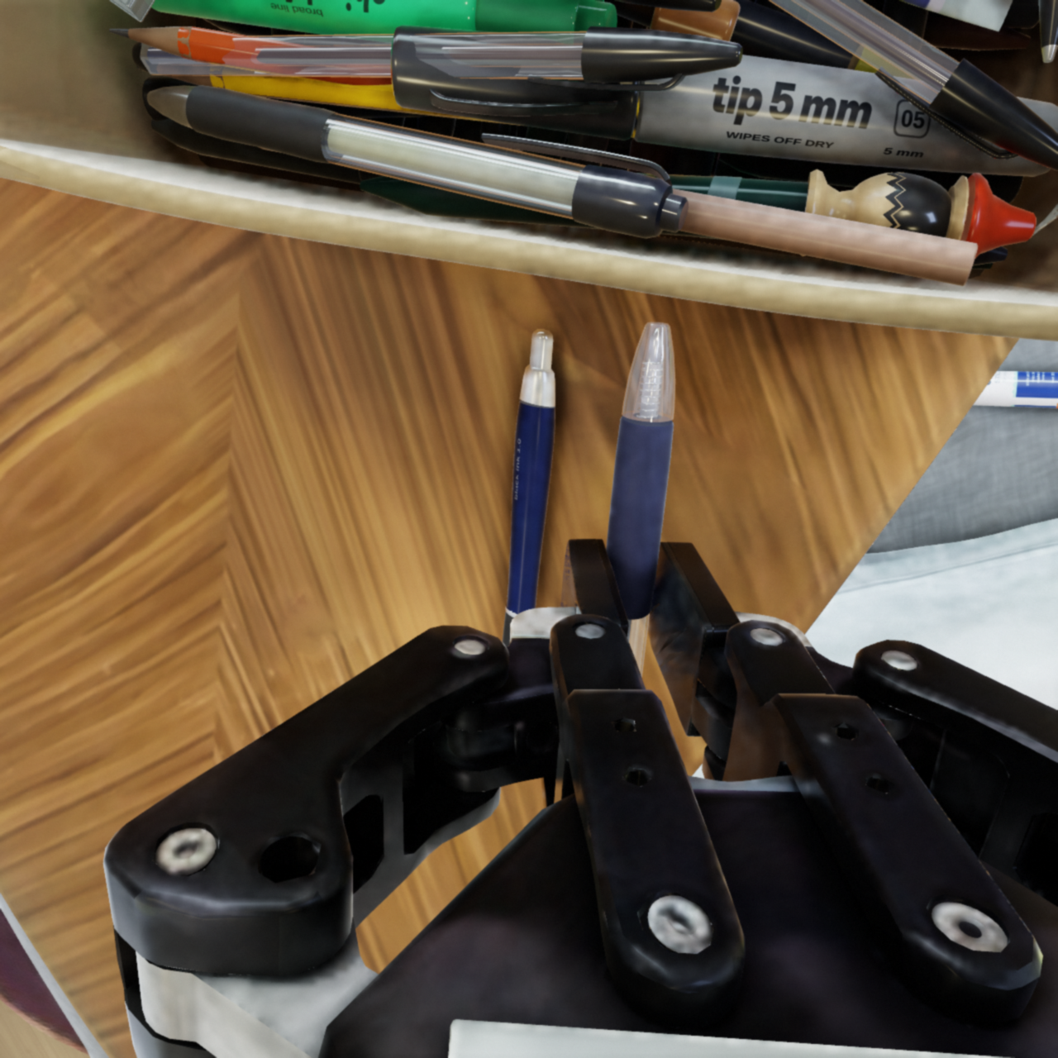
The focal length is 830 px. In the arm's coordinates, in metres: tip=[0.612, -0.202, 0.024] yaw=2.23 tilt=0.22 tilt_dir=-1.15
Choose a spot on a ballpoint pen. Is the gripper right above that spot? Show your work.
Ballpoint pen: pixel (534, 450)
Where the gripper would land: (643, 476)
Offset right in the image ≈ -0.032 m
Offset up in the image ≈ 0.007 m
Image right, in the arm's axes = (cos(yaw), sin(yaw)) = (cos(2.23), sin(2.23)) = (-0.612, 0.790)
Image up, in the arm's axes = (-sin(yaw), cos(yaw)) = (-0.790, -0.612)
Move = offset right × image right + offset up × image up = -0.032 × (-0.612, 0.790) + 0.007 × (-0.790, -0.612) = (0.014, -0.030) m
Goal = tip + move = (0.612, -0.202) + (0.014, -0.030) = (0.626, -0.232) m
Distance to move = √(0.014² + (-0.030)²) = 0.033 m
Lined up (within 0.02 m)? 0.033 ≥ 0.02, so no
